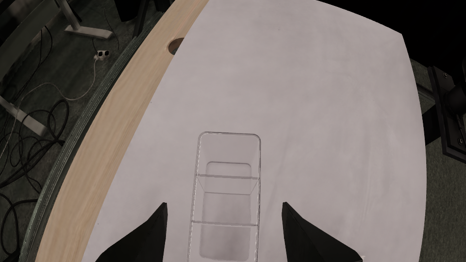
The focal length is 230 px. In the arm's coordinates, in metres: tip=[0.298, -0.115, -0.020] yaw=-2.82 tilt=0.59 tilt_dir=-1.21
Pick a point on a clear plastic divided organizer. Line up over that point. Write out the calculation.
Clear plastic divided organizer: at (213, 237)
Going straight down, the gripper lands at: (225, 220)
Offset right in the picture ≈ -0.009 m
Offset up in the picture ≈ -0.015 m
Picture right, in the arm's axes = (cos(yaw), sin(yaw)) = (cos(-2.82), sin(-2.82)) = (-0.949, -0.316)
Picture up, in the arm's axes = (-sin(yaw), cos(yaw)) = (0.316, -0.949)
Move = offset right · picture right + offset up · picture up = -0.009 · (-0.949, -0.316) + (-0.015) · (0.316, -0.949) = (0.004, 0.017) m
Goal = tip + move = (0.298, -0.115) + (0.004, 0.017) = (0.302, -0.098) m
Distance to move = √(0.004² + 0.017²) = 0.017 m
Lined up already (within 0.02 m)? 0.017 < 0.02, so yes
